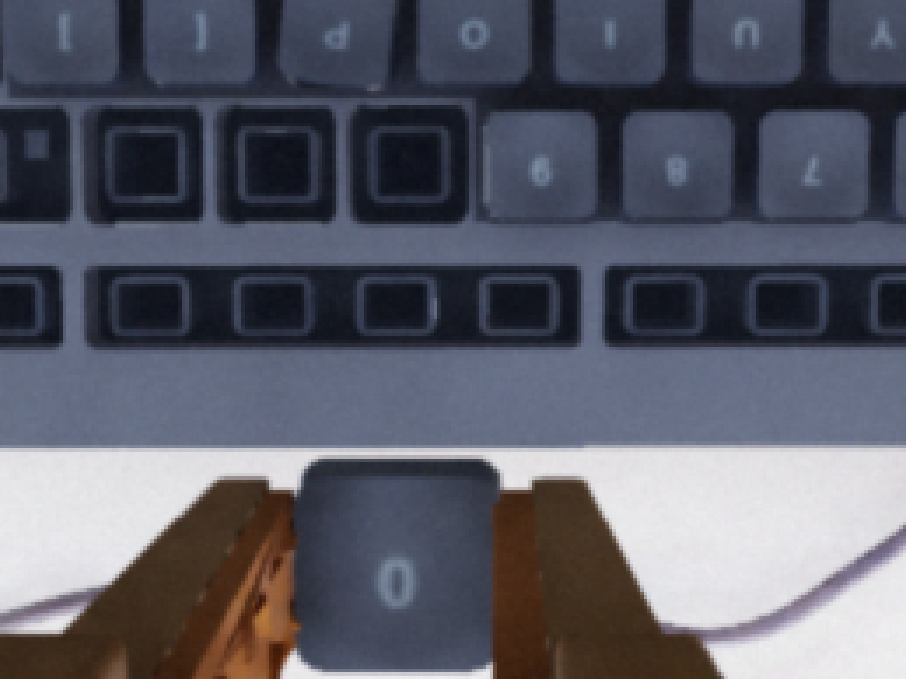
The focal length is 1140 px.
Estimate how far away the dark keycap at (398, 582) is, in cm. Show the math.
Actual size ≈ 1.6 cm
Edge pixels: (398, 459), (398, 671)
Size in pixels = 671 − 459 = 212 px
Distance = focal length × actual size ÷ size in pixels = 1140 × 1.6 ÷ 212 = 8.6 cm
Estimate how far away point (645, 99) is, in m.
0.17
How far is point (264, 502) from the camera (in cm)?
8.6
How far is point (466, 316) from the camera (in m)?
0.17
